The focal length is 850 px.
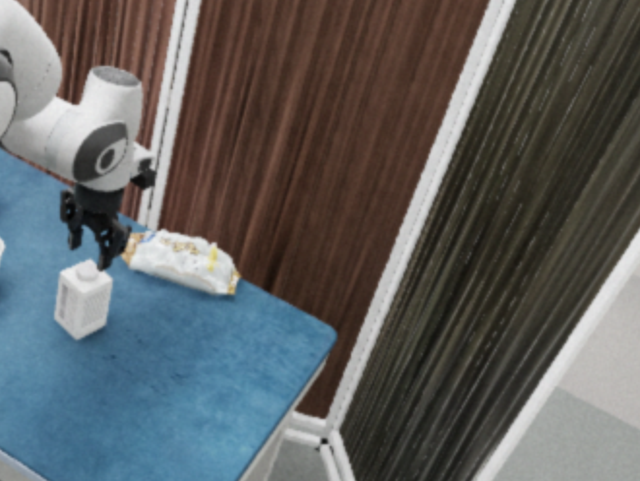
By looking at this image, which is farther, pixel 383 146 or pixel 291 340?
pixel 383 146

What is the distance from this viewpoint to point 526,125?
5.029ft

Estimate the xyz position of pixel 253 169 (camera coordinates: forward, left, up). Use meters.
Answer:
(1.863, 0.149, 0.157)

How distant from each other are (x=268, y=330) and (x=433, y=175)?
0.526 m

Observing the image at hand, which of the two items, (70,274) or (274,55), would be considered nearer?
(70,274)

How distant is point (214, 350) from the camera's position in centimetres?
150.1

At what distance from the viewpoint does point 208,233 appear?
1987mm

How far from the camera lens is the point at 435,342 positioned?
5.979ft

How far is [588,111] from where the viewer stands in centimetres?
137.4

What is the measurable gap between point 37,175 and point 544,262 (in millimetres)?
1032

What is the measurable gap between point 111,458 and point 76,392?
136 mm

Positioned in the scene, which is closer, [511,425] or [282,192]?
[511,425]

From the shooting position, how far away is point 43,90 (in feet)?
2.957

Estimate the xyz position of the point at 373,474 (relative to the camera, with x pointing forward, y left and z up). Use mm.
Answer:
(2075, -127, -562)

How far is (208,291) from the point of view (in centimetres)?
160.2

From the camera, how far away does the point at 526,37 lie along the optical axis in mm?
1550

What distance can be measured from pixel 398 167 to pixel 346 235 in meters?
0.213

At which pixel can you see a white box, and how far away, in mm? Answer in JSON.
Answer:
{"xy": [84, 313], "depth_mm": 1398}
